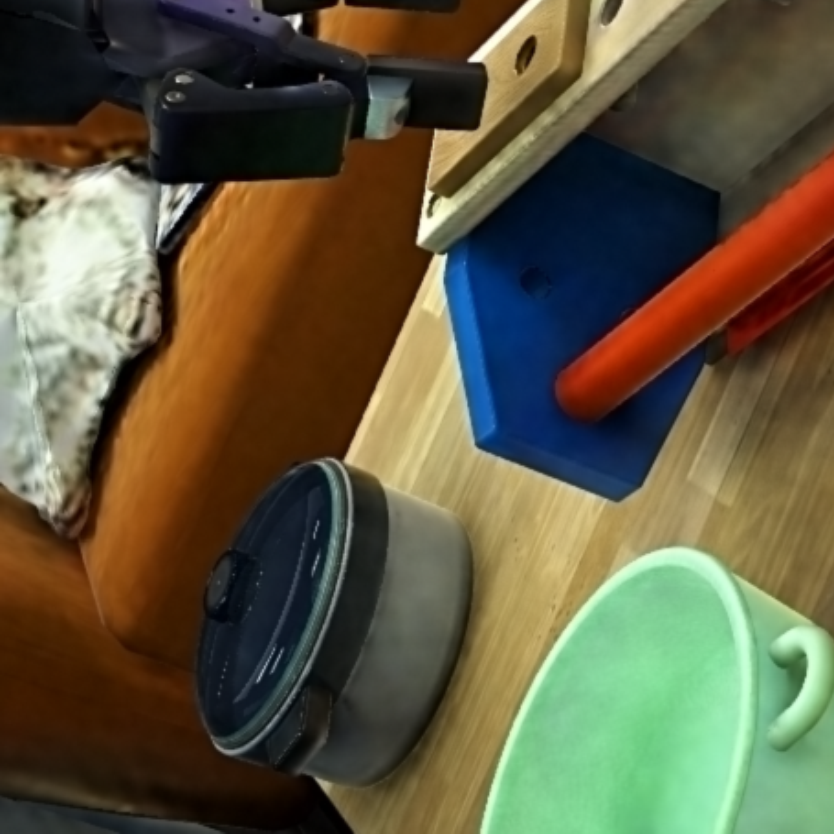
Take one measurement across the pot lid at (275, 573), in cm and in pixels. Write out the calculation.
Physical size ≈ 11.9 cm
Edge pixels: (214, 740), (319, 458)
Size in the image = sqrt((319 - 214)^2 + (740 - 458)^2) = 301 px
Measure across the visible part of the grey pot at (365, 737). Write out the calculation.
Physical size ≈ 11.8 cm
Edge pixels: (309, 774), (417, 496)
Size in the image = sqrt((417 - 309)^2 + (774 - 496)^2) = 298 px
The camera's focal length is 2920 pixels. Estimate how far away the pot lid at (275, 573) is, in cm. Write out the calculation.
Depth = focal length * physical size / size in the image = 2920 * 11.9 / 301 = 115.4 cm
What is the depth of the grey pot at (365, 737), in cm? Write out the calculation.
Depth = focal length * physical size / size in the image = 2920 * 11.8 / 298 = 115.6 cm
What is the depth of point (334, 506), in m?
1.141
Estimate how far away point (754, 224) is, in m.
0.896
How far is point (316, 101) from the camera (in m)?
0.867
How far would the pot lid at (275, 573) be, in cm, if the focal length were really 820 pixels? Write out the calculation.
Depth = focal length * physical size / size in the image = 820 * 11.9 / 301 = 32.4 cm
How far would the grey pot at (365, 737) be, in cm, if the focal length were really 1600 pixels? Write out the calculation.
Depth = focal length * physical size / size in the image = 1600 * 11.8 / 298 = 63.4 cm
